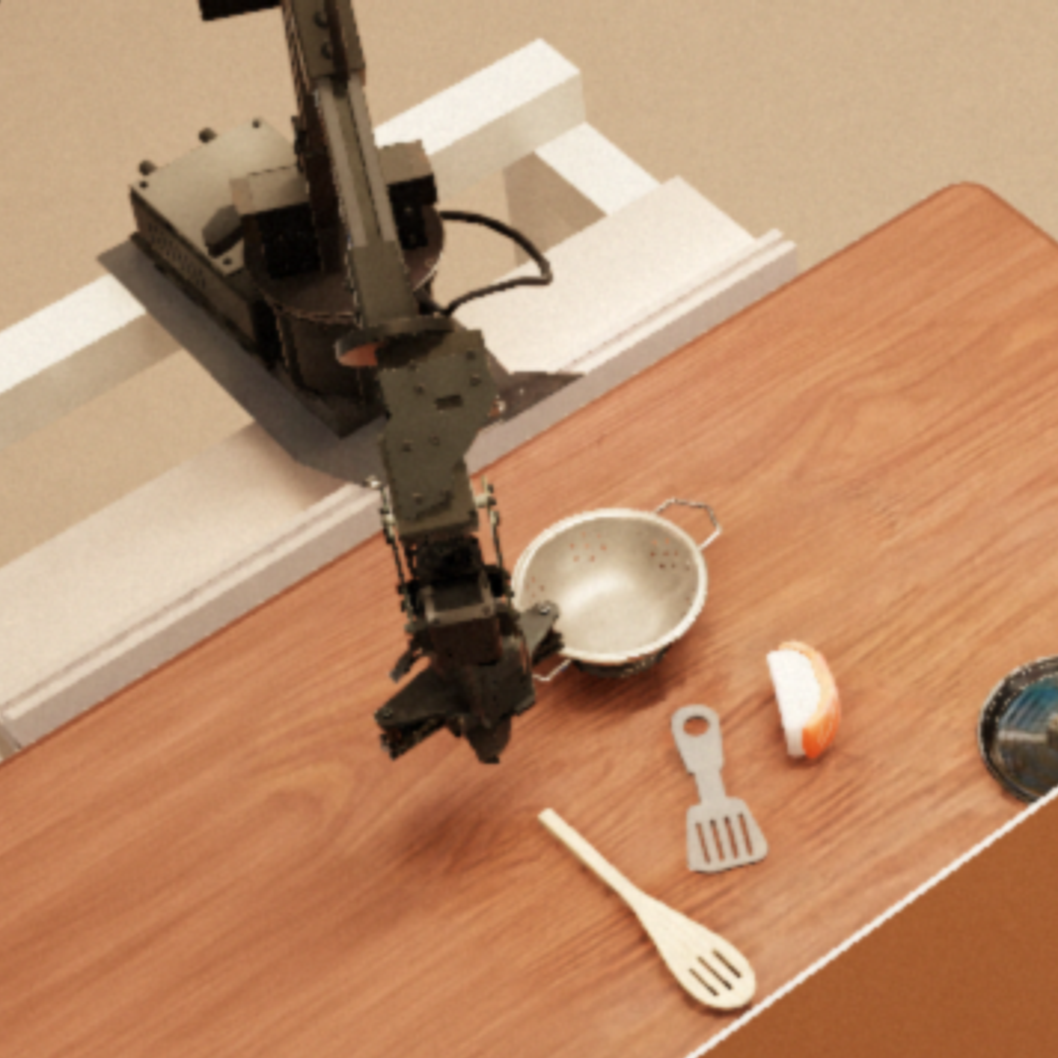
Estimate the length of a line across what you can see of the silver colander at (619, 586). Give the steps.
Physical size ~ 8.6 cm
Endpoints: (609, 508), (631, 677)
Apparent size = sqrt((631 - 609)**2 + (677 - 508)**2) = 170 px
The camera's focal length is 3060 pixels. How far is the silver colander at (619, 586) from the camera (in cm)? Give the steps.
Distance from the camera = focal length * physical size / apparent size = 3060 * 8.6 / 170 = 154.8 cm
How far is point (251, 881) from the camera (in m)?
1.444
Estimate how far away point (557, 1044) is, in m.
1.391
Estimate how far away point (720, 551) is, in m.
1.569
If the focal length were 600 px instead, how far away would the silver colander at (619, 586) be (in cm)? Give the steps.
Distance from the camera = focal length * physical size / apparent size = 600 * 8.6 / 170 = 30.4 cm
